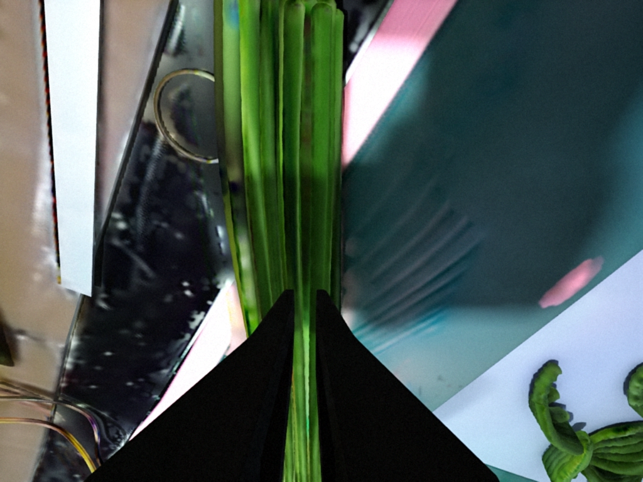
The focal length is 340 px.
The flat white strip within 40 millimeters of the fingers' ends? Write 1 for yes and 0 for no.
0

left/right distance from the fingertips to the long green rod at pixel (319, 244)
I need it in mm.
About 5 millimeters to the right.

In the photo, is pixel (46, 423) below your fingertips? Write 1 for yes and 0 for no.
1.

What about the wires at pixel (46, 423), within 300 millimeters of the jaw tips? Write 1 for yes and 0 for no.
1

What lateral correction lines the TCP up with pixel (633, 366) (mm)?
About 179 millimeters to the right, I think.

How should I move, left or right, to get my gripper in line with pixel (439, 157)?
I'm going with right.

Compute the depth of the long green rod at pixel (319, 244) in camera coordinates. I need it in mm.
I'd estimate 127 millimeters.

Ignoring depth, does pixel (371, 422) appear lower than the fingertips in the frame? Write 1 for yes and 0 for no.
1.

